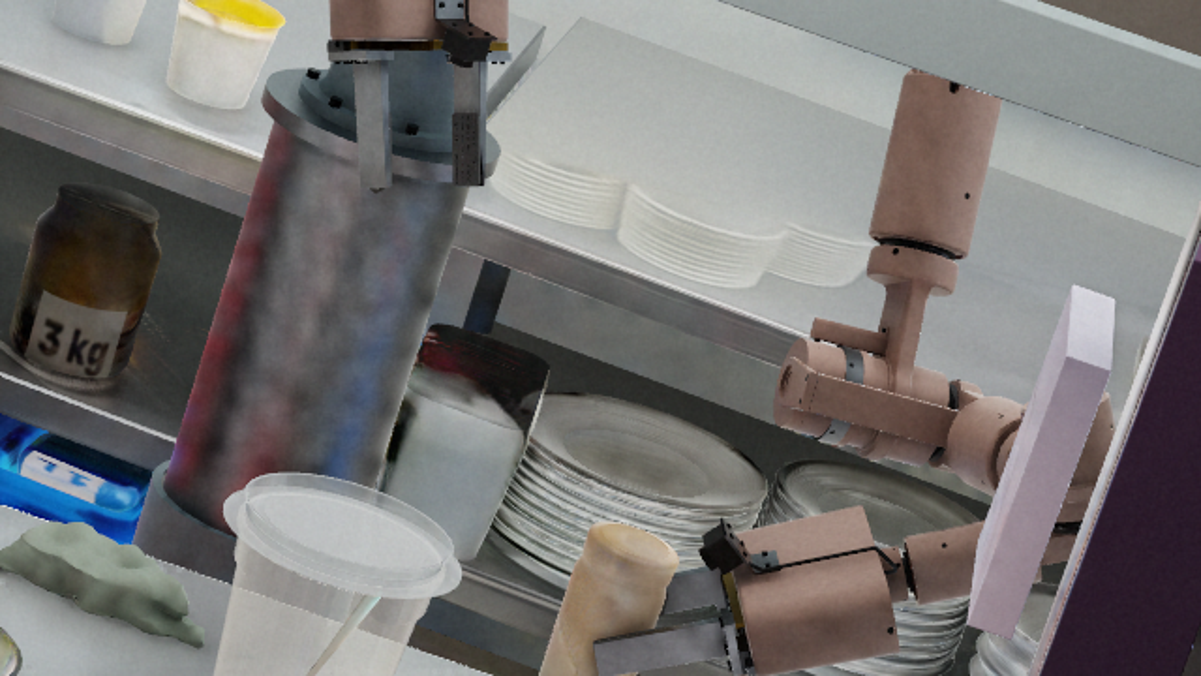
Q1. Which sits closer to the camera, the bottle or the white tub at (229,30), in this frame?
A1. the bottle

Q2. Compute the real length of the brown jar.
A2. 19 cm

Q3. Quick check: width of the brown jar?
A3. 12 cm

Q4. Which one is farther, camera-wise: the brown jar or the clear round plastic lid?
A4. the brown jar

